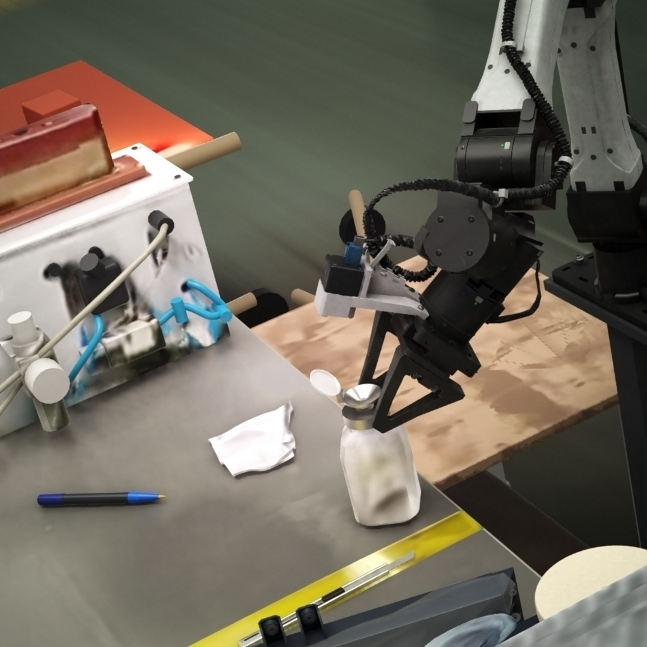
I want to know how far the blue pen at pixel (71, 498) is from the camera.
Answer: 1.55 m
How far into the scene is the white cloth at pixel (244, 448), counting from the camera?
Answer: 1.56 m
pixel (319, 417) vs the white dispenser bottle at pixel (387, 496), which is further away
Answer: pixel (319, 417)
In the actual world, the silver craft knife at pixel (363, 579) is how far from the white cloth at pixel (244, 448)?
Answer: 0.26 m
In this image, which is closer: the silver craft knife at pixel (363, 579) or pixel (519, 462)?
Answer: the silver craft knife at pixel (363, 579)
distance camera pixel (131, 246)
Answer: 1.70 m
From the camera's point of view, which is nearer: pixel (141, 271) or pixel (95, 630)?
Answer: pixel (95, 630)
